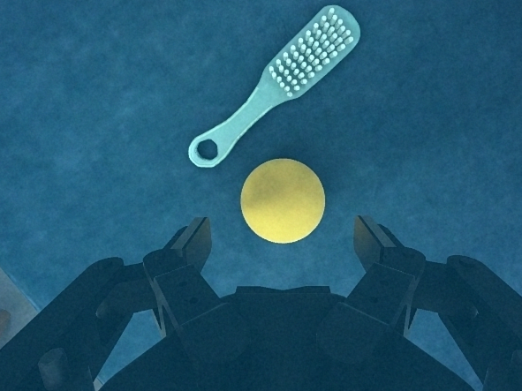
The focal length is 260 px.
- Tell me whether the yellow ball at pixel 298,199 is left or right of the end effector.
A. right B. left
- A
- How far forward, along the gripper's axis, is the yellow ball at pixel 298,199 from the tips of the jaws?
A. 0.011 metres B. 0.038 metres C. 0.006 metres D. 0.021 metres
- D
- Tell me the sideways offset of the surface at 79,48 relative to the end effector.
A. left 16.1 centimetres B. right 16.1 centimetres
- A
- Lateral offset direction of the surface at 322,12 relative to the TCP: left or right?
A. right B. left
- A
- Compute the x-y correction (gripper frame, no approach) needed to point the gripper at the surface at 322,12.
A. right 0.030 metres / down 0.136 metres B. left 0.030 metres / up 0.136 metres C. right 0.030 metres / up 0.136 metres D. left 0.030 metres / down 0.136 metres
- C
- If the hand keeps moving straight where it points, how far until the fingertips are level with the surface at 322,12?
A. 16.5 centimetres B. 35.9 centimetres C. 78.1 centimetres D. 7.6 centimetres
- D
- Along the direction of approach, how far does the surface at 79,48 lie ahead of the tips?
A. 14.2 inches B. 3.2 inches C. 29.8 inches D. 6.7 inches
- B
